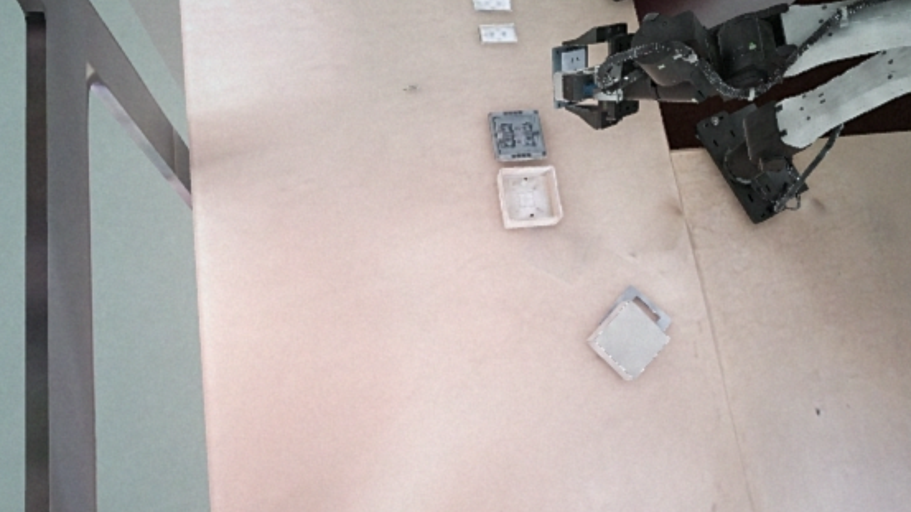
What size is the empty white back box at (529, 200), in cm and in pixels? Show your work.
Actual size ≈ 9.5 cm
Edges: (527, 166), (532, 225)
Apparent size = √((532 − 527)² + (225 − 166)²) = 59 px
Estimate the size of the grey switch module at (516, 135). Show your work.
Actual size ≈ 8.3 cm
Edges: (491, 138), (541, 133)
Apparent size = √((541 − 491)² + (138 − 133)²) = 50 px
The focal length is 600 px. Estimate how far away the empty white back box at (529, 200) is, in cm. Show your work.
Depth = focal length × actual size ÷ apparent size = 600 × 9.5 ÷ 59 = 96.6 cm
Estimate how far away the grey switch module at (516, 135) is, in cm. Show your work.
Depth = focal length × actual size ÷ apparent size = 600 × 8.3 ÷ 50 = 99.6 cm
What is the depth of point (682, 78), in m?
0.69
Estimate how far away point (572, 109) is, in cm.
85.1
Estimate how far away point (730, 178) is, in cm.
100.5
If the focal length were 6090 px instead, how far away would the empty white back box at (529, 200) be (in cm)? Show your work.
Depth = focal length × actual size ÷ apparent size = 6090 × 9.5 ÷ 59 = 980.6 cm
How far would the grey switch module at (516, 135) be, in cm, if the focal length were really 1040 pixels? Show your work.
Depth = focal length × actual size ÷ apparent size = 1040 × 8.3 ÷ 50 = 172.6 cm
